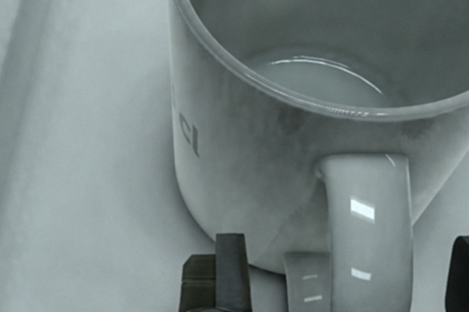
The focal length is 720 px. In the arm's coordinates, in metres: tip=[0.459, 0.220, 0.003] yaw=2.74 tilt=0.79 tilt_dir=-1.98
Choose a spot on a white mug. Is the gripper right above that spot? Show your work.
White mug: pixel (350, 52)
Spot straight below the gripper: (320, 308)
Error right in the image ≈ 0.016 m
Error up in the image ≈ 0.088 m
Image right, in the arm's axes = (cos(yaw), sin(yaw)) = (cos(2.74), sin(2.74)) = (-0.920, 0.391)
Image up, in the arm's axes = (-sin(yaw), cos(yaw)) = (-0.391, -0.920)
Move = error right · image right + error up · image up = 0.016 · (-0.920, 0.391) + 0.088 · (-0.391, -0.920) = (-0.049, -0.075) m
New position = tip + move = (0.459, 0.220) + (-0.049, -0.075) = (0.410, 0.145) m
Length of the move = √((-0.049)² + (-0.075)²) = 0.090 m
Lined up (within 0.02 m)? 0.090 ≥ 0.02, so no
